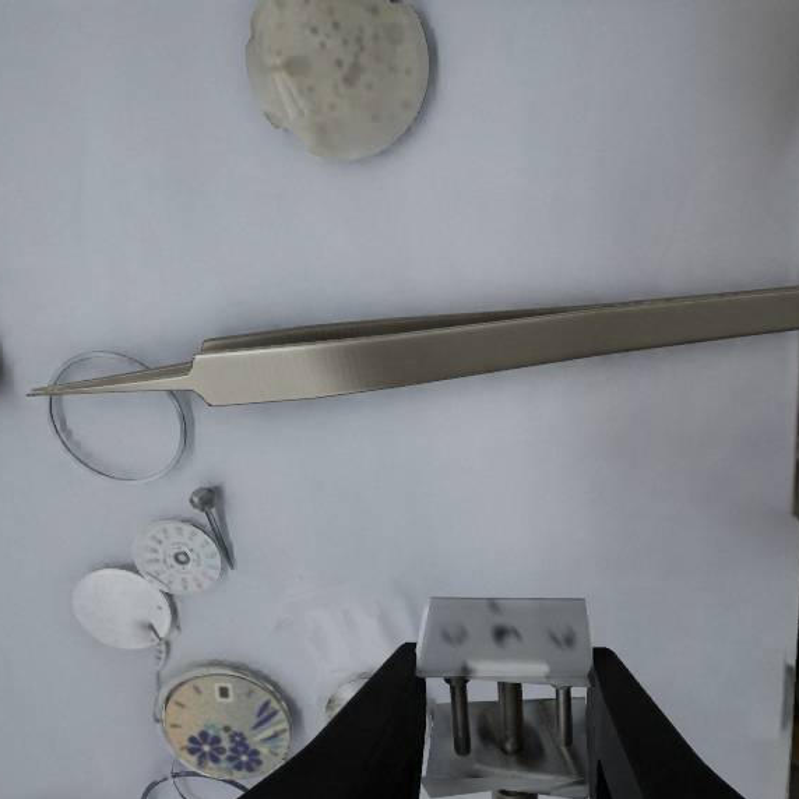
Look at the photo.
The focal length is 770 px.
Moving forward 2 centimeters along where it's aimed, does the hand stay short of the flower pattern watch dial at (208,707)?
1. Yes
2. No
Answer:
1.
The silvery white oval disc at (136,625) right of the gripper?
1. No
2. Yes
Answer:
1.
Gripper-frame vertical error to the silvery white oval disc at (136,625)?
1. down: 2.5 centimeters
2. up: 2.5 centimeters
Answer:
1.
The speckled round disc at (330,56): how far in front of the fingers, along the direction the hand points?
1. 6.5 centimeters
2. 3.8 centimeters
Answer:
2.
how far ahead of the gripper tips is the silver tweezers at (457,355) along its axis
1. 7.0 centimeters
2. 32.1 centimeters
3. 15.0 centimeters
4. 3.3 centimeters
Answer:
4.
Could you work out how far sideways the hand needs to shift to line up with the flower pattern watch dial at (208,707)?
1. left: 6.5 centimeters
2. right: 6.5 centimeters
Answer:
1.
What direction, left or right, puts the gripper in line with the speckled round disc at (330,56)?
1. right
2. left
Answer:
2.
